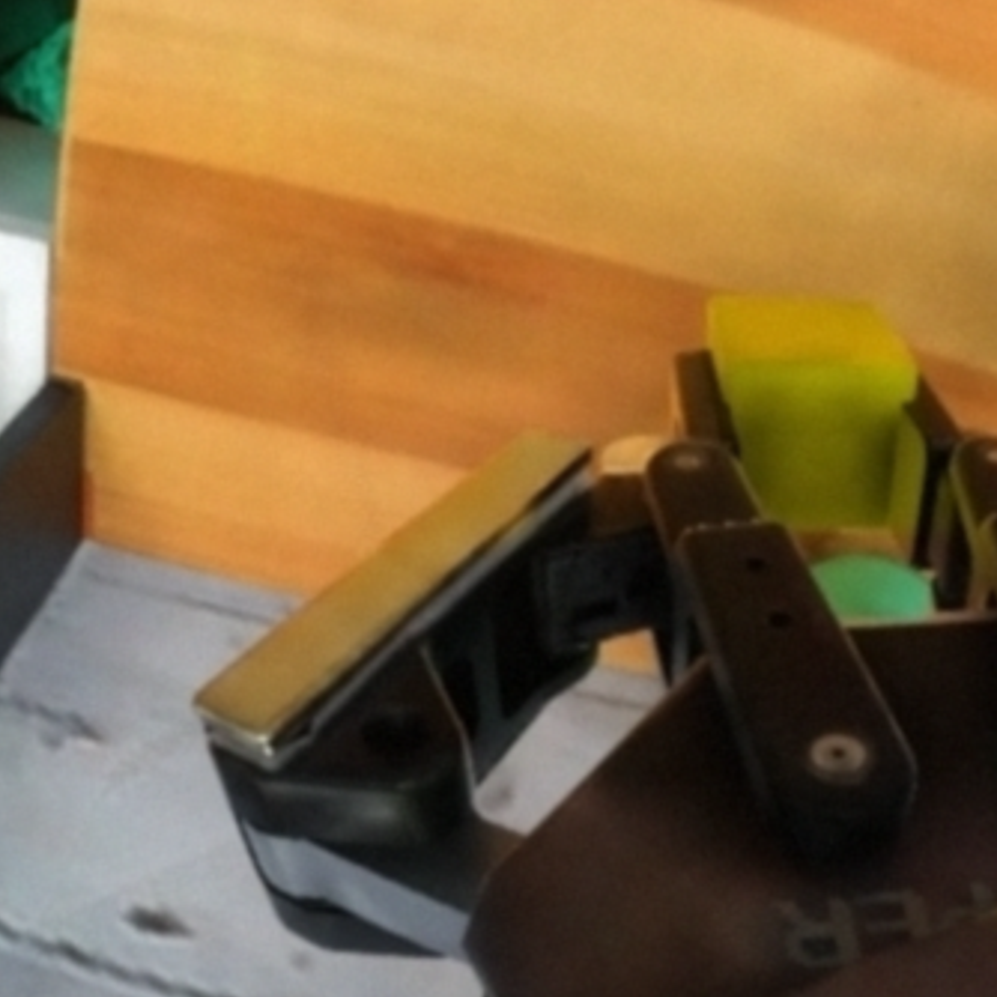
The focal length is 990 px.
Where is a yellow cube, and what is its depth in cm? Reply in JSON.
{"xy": [798, 362], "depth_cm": 14.2}
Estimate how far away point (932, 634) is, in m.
0.10
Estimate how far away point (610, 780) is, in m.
0.08
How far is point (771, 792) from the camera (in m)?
0.07
